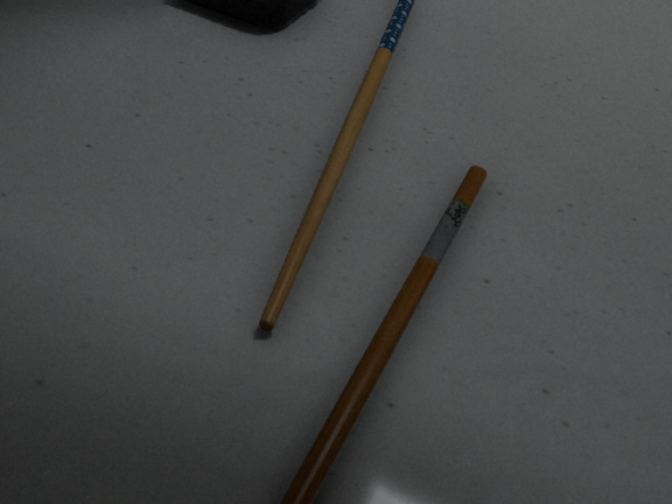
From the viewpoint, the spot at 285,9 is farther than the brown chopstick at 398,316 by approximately 121mm.
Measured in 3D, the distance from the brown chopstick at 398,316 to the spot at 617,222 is 104mm.
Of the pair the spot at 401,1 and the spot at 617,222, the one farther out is the spot at 401,1.
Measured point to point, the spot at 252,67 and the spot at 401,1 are 93mm apart.
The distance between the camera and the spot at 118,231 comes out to 228mm.
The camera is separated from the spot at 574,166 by 288mm.
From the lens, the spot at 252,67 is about 309mm away.
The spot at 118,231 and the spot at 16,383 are 59mm apart.
